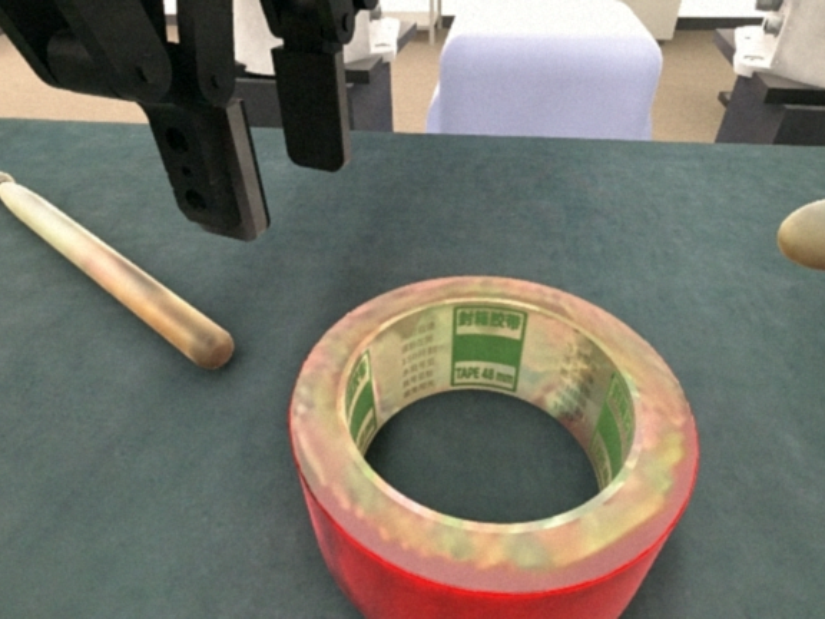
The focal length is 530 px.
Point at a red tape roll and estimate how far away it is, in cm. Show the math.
Pixel: (365, 513)
Edge pixels: (292, 447), (697, 447)
Size in the image = 697 - 292 = 405 px
True size ≈ 9.6 cm
Depth = focal length * true size / size in the image = 530 * 9.6 / 405 = 12.6 cm
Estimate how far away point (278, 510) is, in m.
0.160
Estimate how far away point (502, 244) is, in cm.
27.1
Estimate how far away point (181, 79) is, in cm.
11.4
